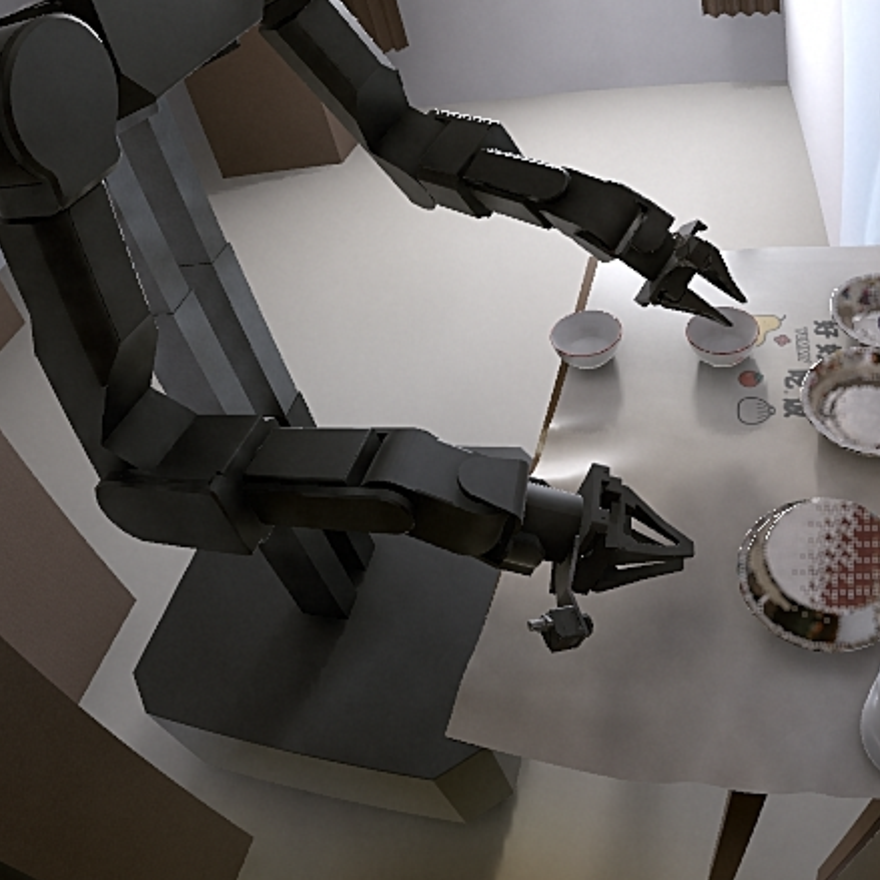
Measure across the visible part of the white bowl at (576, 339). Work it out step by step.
Physical size: about 8.4 cm
Opposite edges: (551, 339), (621, 339)
Size in pixels = 621 - 551 = 70 px
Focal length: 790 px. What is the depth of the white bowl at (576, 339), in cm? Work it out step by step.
Distance from the camera = focal length * physical size / size in pixels = 790 * 8.4 / 70 = 94.8 cm
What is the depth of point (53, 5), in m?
0.517
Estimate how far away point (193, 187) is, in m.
0.839
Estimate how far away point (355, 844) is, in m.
1.067
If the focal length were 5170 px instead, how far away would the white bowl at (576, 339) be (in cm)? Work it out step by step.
Distance from the camera = focal length * physical size / size in pixels = 5170 * 8.4 / 70 = 620.4 cm
